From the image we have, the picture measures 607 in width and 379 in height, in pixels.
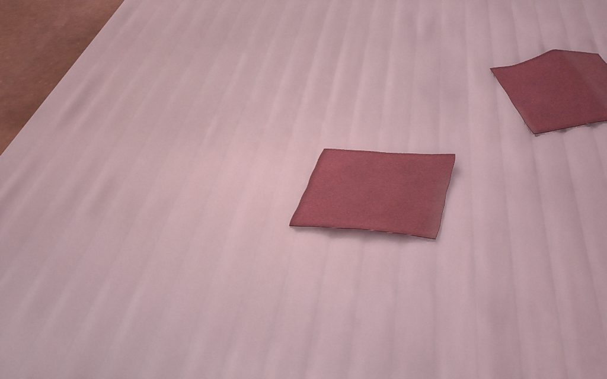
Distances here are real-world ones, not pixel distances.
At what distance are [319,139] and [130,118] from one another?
168 mm

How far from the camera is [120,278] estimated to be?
43.8 cm

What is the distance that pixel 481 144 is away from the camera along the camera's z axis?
520mm

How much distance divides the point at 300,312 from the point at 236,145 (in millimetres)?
179

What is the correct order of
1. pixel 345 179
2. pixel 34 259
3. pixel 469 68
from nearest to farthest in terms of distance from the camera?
1. pixel 34 259
2. pixel 345 179
3. pixel 469 68

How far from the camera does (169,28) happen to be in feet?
2.31

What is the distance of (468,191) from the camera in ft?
1.58

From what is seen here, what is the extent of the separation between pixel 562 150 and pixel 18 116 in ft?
3.19

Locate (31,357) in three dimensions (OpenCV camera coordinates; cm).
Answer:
(-15.9, 9.8, 39.6)

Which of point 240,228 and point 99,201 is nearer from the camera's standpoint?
point 240,228

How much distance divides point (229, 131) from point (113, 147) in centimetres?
9.5

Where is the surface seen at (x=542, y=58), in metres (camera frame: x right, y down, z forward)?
(0.210, -0.116, 0.596)

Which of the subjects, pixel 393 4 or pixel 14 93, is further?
pixel 14 93

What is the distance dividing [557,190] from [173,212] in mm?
272

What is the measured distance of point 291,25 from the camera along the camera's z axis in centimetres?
69.0

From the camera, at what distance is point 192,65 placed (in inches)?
25.27

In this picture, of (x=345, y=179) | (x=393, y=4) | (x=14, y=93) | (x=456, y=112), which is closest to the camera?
(x=345, y=179)

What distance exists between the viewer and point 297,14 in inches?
27.87

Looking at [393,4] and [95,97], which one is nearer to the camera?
[95,97]

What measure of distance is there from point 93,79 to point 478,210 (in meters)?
0.38

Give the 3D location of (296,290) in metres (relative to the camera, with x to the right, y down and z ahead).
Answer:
(-0.004, 0.063, 0.420)

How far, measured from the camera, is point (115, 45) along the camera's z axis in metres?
0.68

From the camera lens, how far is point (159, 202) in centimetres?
49.3
